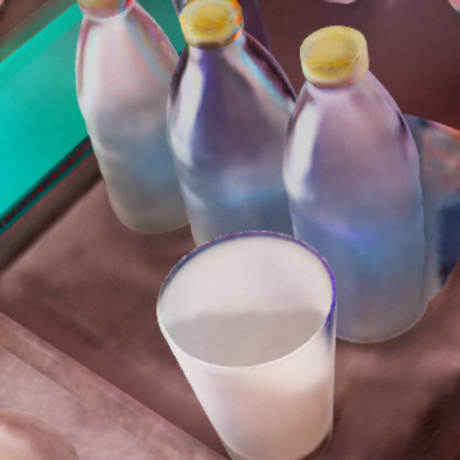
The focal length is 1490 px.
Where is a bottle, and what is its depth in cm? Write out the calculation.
Position in the image: (345, 210)
Edge pixels: (292, 219), (421, 198)
Apparent span = √((421 - 292)² + (219 - 198)²) = 131 px
True span ≈ 6.1 cm
Distance from the camera = focal length × true span / apparent span = 1490 × 6.1 / 131 = 69.4 cm
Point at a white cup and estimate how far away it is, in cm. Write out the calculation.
Position in the image: (251, 287)
Edge pixels: (171, 350), (334, 355)
Apparent span = √((334 - 171)² + (355 - 350)²) = 163 px
True span ≈ 7.4 cm
Distance from the camera = focal length × true span / apparent span = 1490 × 7.4 / 163 = 67.6 cm
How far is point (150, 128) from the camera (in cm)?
78.2
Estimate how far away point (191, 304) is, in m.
0.701
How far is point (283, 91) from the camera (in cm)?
72.1
